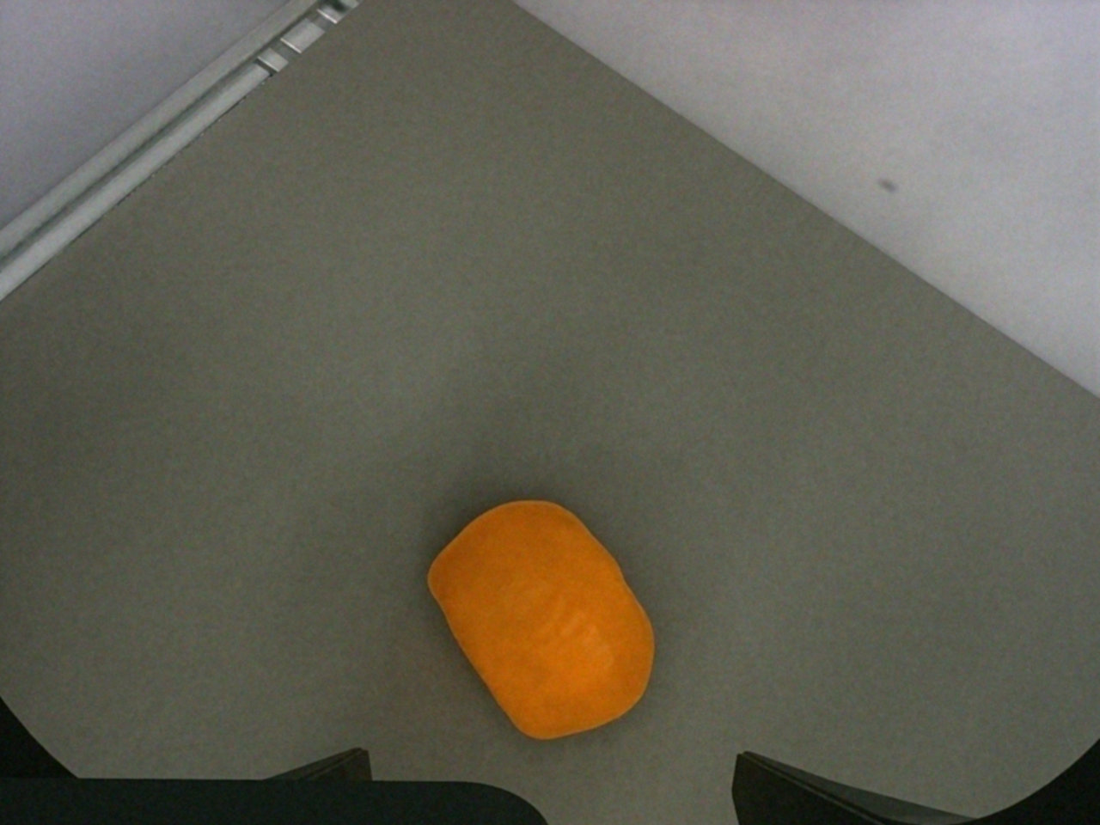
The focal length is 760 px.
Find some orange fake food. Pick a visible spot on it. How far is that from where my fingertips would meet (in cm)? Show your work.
Where the fingertips would meet: at (552, 768), depth ≈ 15.3 cm
Orange fake food: at (535, 649), depth ≈ 25.2 cm
Forward = object depth - fingertip depth = 25.2 - 15.3 = 9.9 cm
Right of the fingertips ≈ -0.5 cm
Down from the fingertips ≈ 0.7 cm
Distance = sqrt(forward^2 + right^2 + down^2) = sqrt(9.9^2 + (-0.5)^2 + 0.7^2) = 9.9 cm
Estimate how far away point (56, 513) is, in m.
0.301
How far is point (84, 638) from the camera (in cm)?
28.8
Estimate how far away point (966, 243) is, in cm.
40.5
